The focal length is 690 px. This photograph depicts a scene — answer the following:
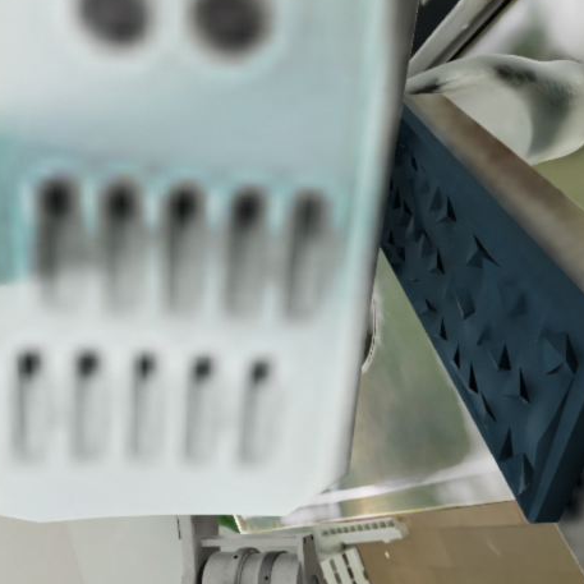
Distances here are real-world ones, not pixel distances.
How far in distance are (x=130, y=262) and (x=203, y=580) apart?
721mm

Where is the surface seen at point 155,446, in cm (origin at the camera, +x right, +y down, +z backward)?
(-1.9, 2.1, -9.3)

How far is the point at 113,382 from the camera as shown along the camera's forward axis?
0.292 feet

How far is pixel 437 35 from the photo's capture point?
0.51 m

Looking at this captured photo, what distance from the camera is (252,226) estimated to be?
83mm

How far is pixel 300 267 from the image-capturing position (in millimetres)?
85

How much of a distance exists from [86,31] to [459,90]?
1.217ft

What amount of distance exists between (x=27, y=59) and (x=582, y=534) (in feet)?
0.22

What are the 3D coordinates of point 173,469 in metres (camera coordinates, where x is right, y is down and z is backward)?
(-0.017, 0.024, -0.095)

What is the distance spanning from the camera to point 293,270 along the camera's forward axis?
3.37 inches

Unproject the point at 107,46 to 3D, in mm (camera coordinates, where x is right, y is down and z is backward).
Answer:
(-20, -27, -73)

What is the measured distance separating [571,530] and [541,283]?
19 millimetres

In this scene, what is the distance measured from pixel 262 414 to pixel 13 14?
5.8 cm

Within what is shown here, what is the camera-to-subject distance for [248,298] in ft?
0.28

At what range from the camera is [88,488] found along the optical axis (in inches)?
3.70

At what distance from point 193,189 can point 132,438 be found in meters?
0.04

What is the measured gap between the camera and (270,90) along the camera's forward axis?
7.7 cm

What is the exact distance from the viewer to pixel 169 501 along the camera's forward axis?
0.10 m
